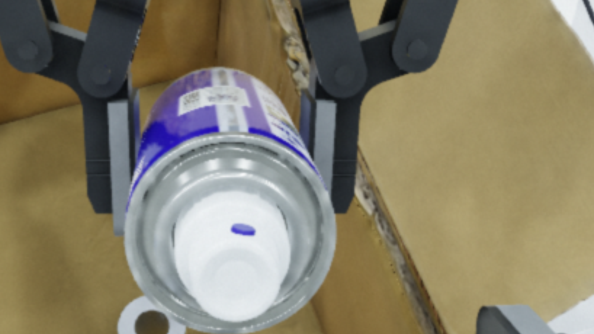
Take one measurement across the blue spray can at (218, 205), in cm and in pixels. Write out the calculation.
True size ≈ 4.3 cm
Edges: (125, 252), (311, 159)
Size in the image = sqrt((311 - 125)^2 + (252 - 159)^2) = 208 px
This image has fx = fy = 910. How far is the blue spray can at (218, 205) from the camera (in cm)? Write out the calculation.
Distance from the camera = focal length * true size / size in the image = 910 * 4.3 / 208 = 18.8 cm
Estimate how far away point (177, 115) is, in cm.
21.3
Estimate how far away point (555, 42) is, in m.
0.341
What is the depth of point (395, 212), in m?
0.416
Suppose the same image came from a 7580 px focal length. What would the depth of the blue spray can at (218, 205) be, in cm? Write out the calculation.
Distance from the camera = focal length * true size / size in the image = 7580 * 4.3 / 208 = 156.7 cm
